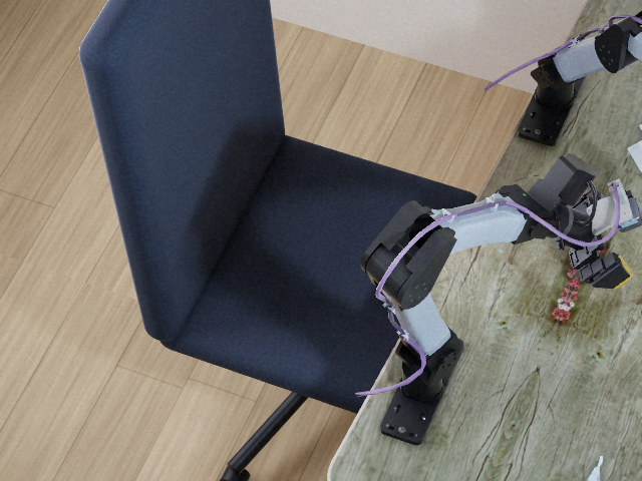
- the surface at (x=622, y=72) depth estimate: 11.6 ft
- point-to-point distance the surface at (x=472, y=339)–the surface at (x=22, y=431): 3.9 ft
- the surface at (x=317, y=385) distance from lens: 11.7 ft
